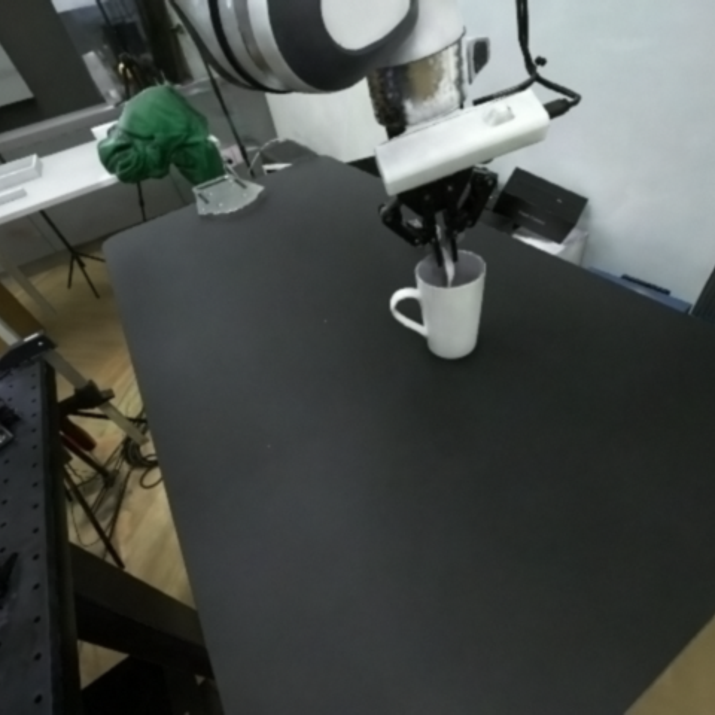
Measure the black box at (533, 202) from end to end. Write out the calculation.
True size ≈ 20.0 cm
Opposite edges: (503, 188), (577, 223)
Size in the image = sqrt((577 - 503)^2 + (223 - 188)^2) = 82 px
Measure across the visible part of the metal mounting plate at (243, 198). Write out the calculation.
True size ≈ 17.6 cm
Opposite edges: (198, 207), (260, 186)
Size in the image = sqrt((260 - 198)^2 + (207 - 186)^2) = 65 px
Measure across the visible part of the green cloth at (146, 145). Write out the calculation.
True size ≈ 46.1 cm
Opposite edges: (101, 163), (208, 123)
Size in the image = sqrt((208 - 101)^2 + (163 - 123)^2) = 114 px
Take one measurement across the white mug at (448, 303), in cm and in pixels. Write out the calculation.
True size ≈ 11.3 cm
Opposite edges: (391, 296), (480, 307)
Size in the image = sqrt((480 - 391)^2 + (307 - 296)^2) = 90 px
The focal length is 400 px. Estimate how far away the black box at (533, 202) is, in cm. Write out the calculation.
Depth = focal length * true size / size in the image = 400 * 20.0 / 82 = 97.6 cm
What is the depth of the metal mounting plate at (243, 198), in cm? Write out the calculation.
Depth = focal length * true size / size in the image = 400 * 17.6 / 65 = 108.3 cm
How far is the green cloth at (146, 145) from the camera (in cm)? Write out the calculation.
Depth = focal length * true size / size in the image = 400 * 46.1 / 114 = 161.8 cm
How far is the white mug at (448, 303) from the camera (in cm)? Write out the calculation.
Depth = focal length * true size / size in the image = 400 * 11.3 / 90 = 50.2 cm
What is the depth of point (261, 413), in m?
0.553
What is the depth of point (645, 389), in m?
0.476
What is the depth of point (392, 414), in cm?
51.4
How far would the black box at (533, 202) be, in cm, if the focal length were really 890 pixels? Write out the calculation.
Depth = focal length * true size / size in the image = 890 * 20.0 / 82 = 217.1 cm
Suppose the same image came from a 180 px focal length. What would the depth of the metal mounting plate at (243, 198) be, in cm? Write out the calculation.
Depth = focal length * true size / size in the image = 180 * 17.6 / 65 = 48.7 cm
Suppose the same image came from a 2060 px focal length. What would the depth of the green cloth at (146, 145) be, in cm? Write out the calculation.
Depth = focal length * true size / size in the image = 2060 * 46.1 / 114 = 833.0 cm
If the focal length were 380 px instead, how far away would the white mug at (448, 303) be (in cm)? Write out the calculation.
Depth = focal length * true size / size in the image = 380 * 11.3 / 90 = 47.7 cm
